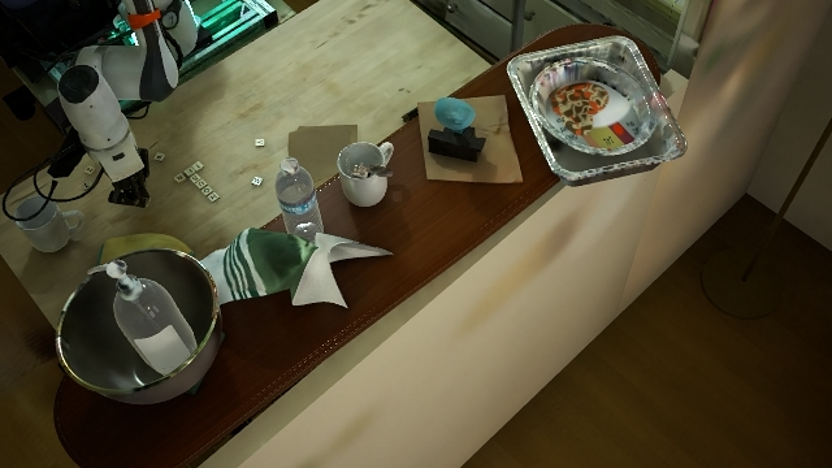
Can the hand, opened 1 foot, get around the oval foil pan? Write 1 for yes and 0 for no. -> 1
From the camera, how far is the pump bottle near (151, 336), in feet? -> I'd estimate 4.5 feet.
